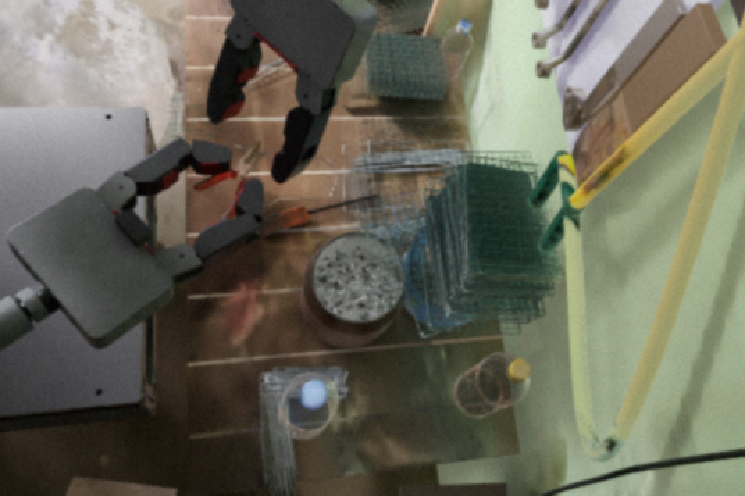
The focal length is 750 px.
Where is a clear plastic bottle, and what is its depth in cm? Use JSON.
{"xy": [295, 423], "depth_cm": 88.0}
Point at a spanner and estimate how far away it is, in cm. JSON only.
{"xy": [538, 39], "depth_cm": 87.9}
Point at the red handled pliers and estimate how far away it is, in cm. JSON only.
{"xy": [241, 167], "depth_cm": 105.8}
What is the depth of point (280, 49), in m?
0.914
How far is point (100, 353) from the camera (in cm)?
116.0
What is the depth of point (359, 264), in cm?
105.7
